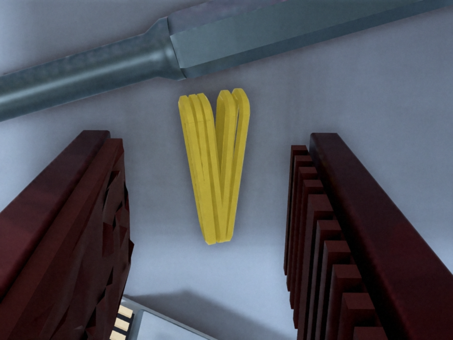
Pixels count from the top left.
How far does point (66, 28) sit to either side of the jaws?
Left 0.022 metres.
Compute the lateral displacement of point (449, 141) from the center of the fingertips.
Right 0.040 metres.
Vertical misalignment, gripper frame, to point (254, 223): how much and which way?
Down 0.010 metres.
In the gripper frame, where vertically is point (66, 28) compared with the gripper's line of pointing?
Up 0.024 metres.
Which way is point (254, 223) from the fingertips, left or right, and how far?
Right 0.007 metres.
